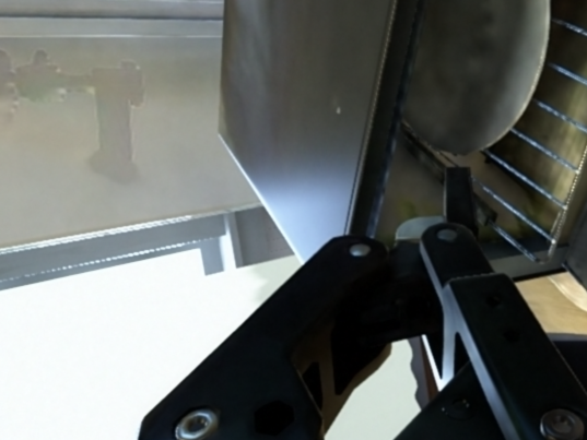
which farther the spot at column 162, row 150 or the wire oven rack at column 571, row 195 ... The spot at column 162, row 150
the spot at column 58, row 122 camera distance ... 4 ft
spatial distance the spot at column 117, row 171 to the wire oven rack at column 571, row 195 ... 3 ft
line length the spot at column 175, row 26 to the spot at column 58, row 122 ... 1 ft
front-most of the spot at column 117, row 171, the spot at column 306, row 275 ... The spot at column 306, row 275
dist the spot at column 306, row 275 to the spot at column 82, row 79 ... 4 ft
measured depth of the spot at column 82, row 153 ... 4 ft
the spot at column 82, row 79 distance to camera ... 4 ft
